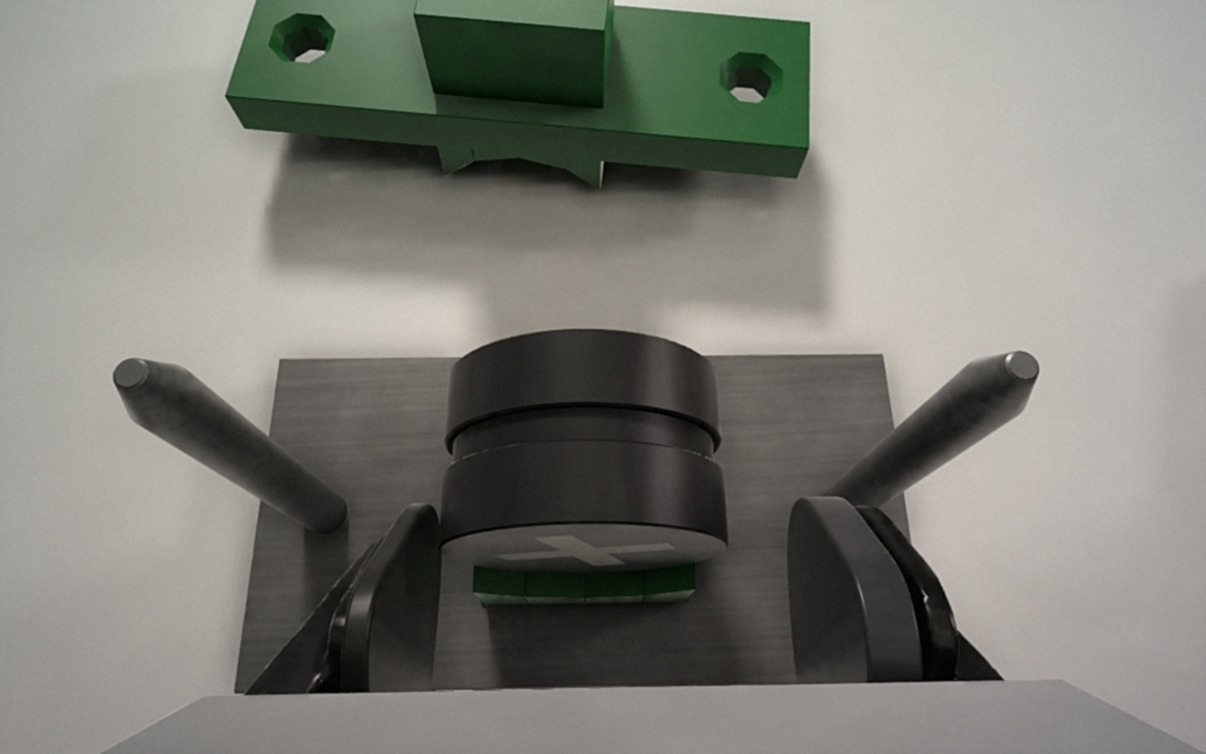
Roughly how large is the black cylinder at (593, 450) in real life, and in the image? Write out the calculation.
Physical size: about 4.4 cm
Opposite edges: (447, 450), (717, 450)
Apparent size = 717 - 447 = 270 px
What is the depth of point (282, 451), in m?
0.14
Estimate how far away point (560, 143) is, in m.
0.20
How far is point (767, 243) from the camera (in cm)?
20.9
